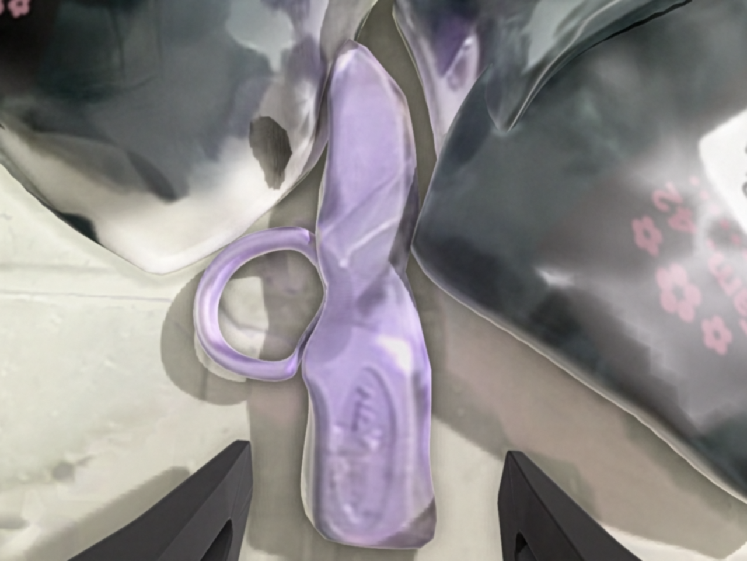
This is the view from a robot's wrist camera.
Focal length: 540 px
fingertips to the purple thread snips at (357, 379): 1.9 cm
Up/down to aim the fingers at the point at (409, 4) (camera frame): Up
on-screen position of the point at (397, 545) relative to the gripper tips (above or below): Below
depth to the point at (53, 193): 14.1 cm
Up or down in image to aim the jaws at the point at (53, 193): Up
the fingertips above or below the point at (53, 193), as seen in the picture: Below
